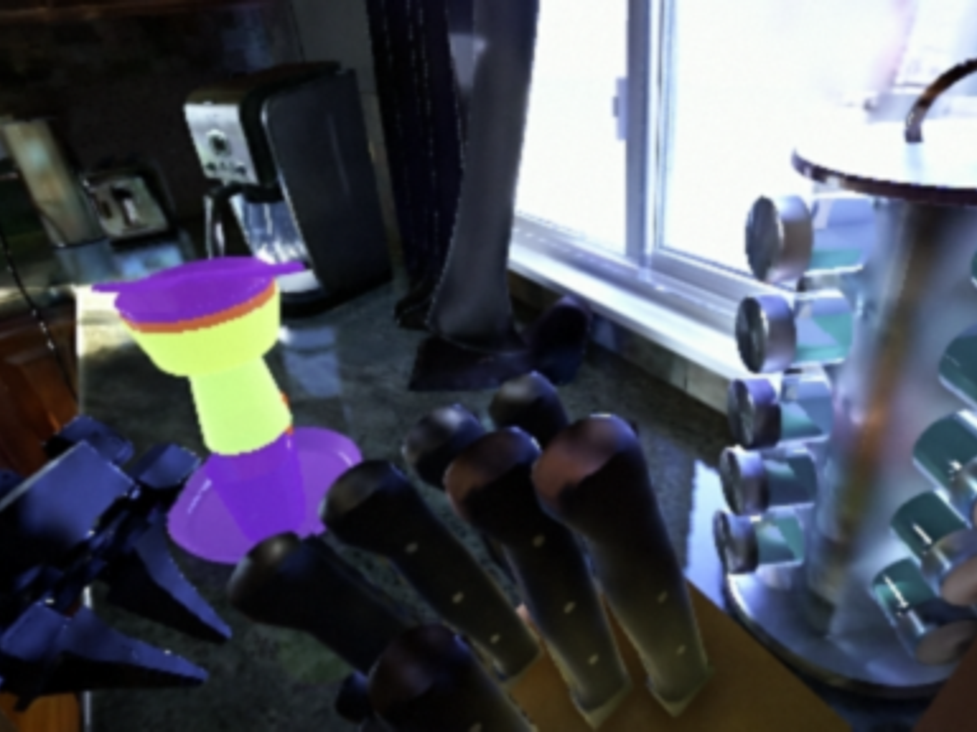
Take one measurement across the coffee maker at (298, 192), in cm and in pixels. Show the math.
True size ≈ 37.7 cm
Edges: (263, 69), (332, 309)
Apparent size = √((332 - 263)² + (309 - 69)²) = 250 px
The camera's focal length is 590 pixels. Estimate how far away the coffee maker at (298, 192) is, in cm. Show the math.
Depth = focal length · true size / apparent size = 590 · 37.7 / 250 = 89.0 cm
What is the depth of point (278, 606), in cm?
14.6
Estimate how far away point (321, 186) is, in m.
0.94
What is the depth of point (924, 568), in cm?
33.2
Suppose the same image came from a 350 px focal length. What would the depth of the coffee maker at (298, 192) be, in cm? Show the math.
Depth = focal length · true size / apparent size = 350 · 37.7 / 250 = 52.8 cm
